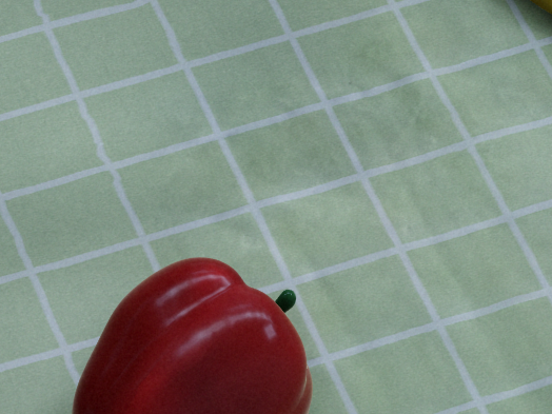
(1) I want to know how far the red bell pepper located at x=184, y=375 is from the camera.
A. 0.82m
B. 1.15m
Solution: B.
(2) Of the surface at x=286, y=7 and the surface at x=295, y=377, which lies nearer to the camera?
A. the surface at x=295, y=377
B. the surface at x=286, y=7
Solution: A.
(3) Depth reading at the surface at x=183, y=248?
A. 0.70m
B. 2.31m
C. 1.27m
D. 4.20m
Solution: C.
(4) Where along the depth axis is the surface at x=485, y=304, counting from the camera?
A. 1.25m
B. 0.88m
Solution: A.
(5) Find the depth of the surface at x=54, y=97.
A. 1.31m
B. 0.73m
Solution: A.
(6) Report the depth value at the surface at x=177, y=133.
A. 1.30m
B. 2.04m
C. 0.83m
Solution: A.
(7) The surface at x=317, y=89 is how far from the camera?
A. 2.18m
B. 1.32m
C. 0.80m
Solution: B.
